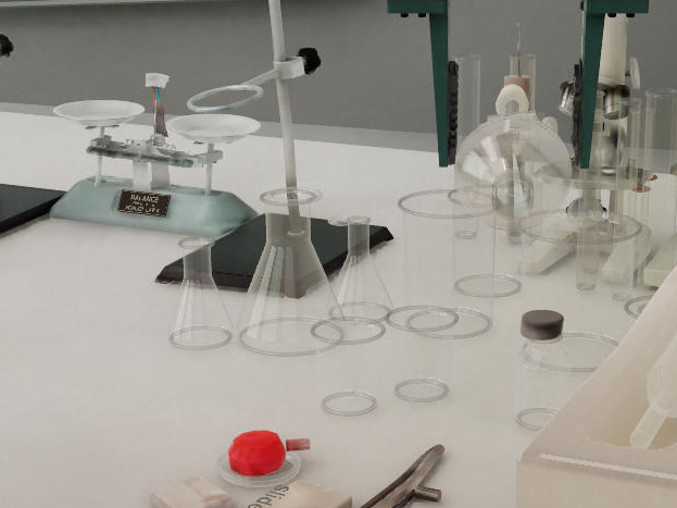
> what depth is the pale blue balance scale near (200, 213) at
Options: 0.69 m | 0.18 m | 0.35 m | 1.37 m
1.37 m
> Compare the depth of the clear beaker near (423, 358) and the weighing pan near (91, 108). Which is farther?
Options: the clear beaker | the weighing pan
the weighing pan
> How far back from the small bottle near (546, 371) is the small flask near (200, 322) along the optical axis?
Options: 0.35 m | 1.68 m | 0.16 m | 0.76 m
0.16 m
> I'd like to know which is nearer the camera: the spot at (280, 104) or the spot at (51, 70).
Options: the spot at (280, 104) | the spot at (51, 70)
the spot at (280, 104)
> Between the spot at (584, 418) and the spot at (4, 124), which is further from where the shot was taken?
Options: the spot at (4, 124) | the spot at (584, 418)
the spot at (4, 124)
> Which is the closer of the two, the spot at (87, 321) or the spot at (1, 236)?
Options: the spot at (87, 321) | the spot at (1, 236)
the spot at (87, 321)
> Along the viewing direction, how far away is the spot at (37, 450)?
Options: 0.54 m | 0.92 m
0.92 m
